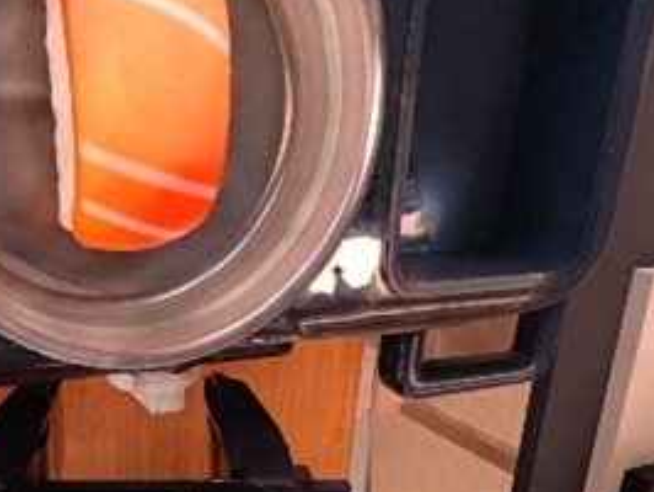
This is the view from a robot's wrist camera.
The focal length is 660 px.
Distance between the salmon at column 163, row 18 and the spot at pixel column 338, row 215 please
(a) 0.053 m (b) 0.074 m
Answer: a
The salmon at column 163, row 18 and the spot at pixel column 338, row 215: which is further from the camera?
(a) the salmon at column 163, row 18 (b) the spot at pixel column 338, row 215
Answer: b
Say which is more distant from the camera: the spot at pixel column 451, row 148 or the spot at pixel column 642, row 488.
(a) the spot at pixel column 451, row 148 (b) the spot at pixel column 642, row 488
Answer: b
Please tell me the depth of the spot at pixel column 581, row 488 as seen from the camera.
(a) 0.363 m (b) 0.094 m (c) 0.047 m (d) 0.184 m
Answer: a
Report the point-to-point distance between the spot at pixel column 507, row 124 and the spot at pixel column 620, row 25.
(a) 0.041 m (b) 0.020 m
Answer: a
Measure the straight-line distance from the spot at pixel column 465, row 301 to the spot at pixel column 451, row 148.
(a) 0.056 m (b) 0.030 m
Answer: a
does the spot at pixel column 507, row 124 sit closer to the lens than the spot at pixel column 465, row 301 does
(a) Yes (b) No
Answer: b
From this vantage point, how far off is the spot at pixel column 620, row 25?
(a) 0.372 m (b) 0.230 m (c) 0.602 m
Answer: b
